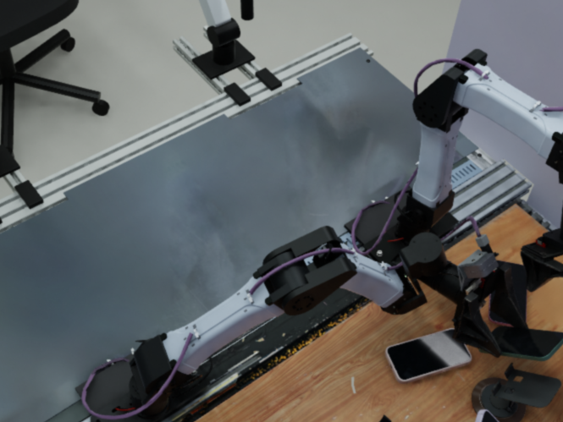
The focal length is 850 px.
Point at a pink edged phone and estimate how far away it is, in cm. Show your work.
Location: (416, 353)
Opposite edges: (422, 336), (434, 375)
Apparent span = sqrt((434 - 422)^2 + (375 - 336)^2) = 41 px
Actual span ≈ 7.7 cm
Depth = focal length * actual span / apparent span = 850 * 7.7 / 41 = 159.6 cm
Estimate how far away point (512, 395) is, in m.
1.41
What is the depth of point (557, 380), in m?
1.40
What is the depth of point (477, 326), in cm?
138.8
